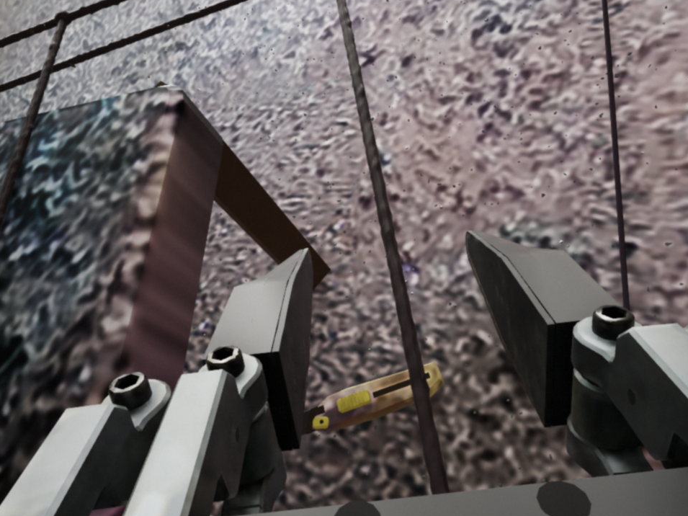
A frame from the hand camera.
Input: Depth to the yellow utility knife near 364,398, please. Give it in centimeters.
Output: 37.9
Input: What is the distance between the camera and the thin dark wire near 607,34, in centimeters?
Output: 47.7
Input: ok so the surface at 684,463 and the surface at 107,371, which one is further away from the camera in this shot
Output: surface at 107,371
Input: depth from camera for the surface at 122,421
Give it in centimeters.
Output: 6.1
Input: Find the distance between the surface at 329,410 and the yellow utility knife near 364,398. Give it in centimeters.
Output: 3.0
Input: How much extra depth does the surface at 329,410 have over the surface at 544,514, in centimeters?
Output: 34.3
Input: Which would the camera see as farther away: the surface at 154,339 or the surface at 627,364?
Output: surface at 154,339
